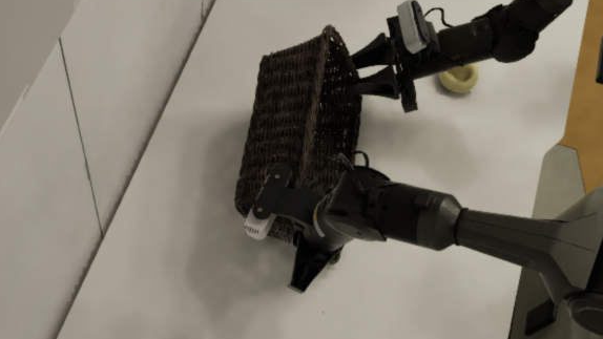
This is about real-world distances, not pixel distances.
The straight-line distance between the point at (242, 175) and the point at (430, 187) is 321 mm.
Between the point at (241, 172) and the point at (526, 153), the lens is nearest to the point at (241, 172).
The scene depth at the point at (242, 175) is 1070 mm.
Seen from the camera, the point at (158, 14) lies at a depth of 1063 mm.
The estimated depth of the point at (168, 62) from the camera is 1215 mm.
The distance from the camera to the point at (430, 187) comes out to 1246 mm.
Looking through the camera, the point at (524, 23) is about 1117 mm away.
